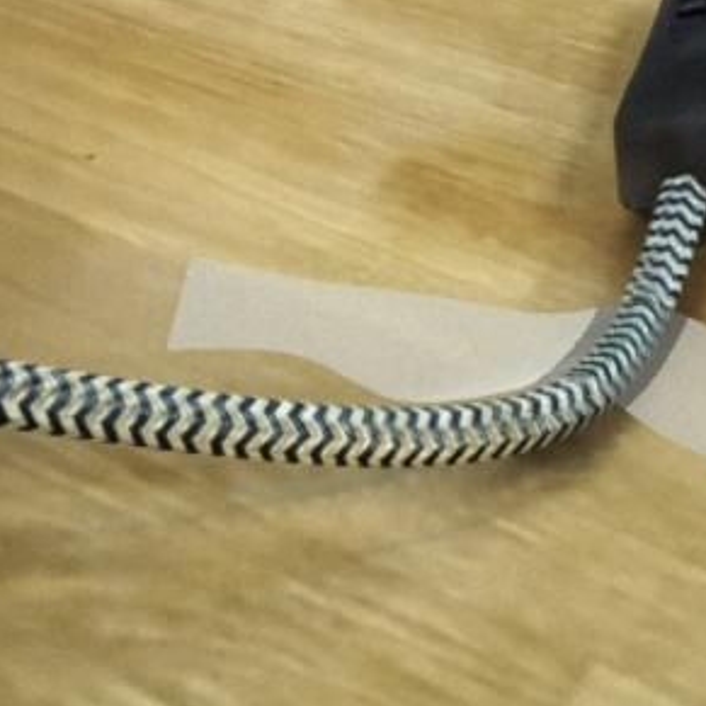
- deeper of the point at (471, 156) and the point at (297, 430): The point at (471, 156).
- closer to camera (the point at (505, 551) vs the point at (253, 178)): The point at (505, 551).
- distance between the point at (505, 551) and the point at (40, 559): 2.0 in.
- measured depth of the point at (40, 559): 5.7 in.
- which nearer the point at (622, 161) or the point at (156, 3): The point at (622, 161).
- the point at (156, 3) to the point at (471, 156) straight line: 2.7 in.
